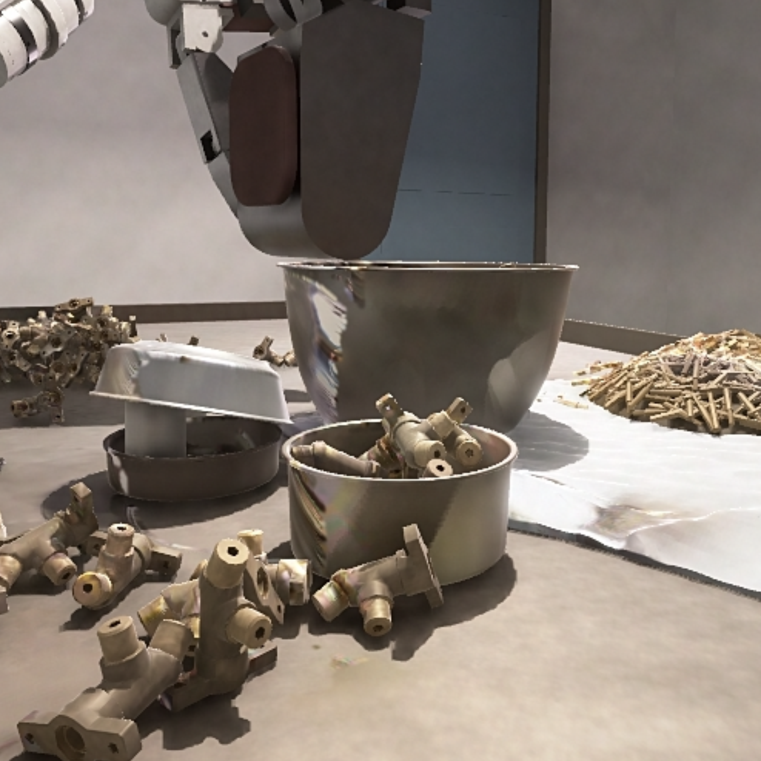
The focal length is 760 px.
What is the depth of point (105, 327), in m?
0.719
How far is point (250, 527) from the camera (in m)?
0.348
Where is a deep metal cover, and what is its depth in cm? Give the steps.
Position in the image: (182, 378)
Edges: (103, 364), (283, 391)
Apparent size = √((283 - 103)² + (391 - 364)²) = 182 px
Actual size ≈ 9.1 cm
Depth = focal length · actual size / apparent size = 760 · 9.1 / 182 = 38.0 cm
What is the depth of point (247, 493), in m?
0.396
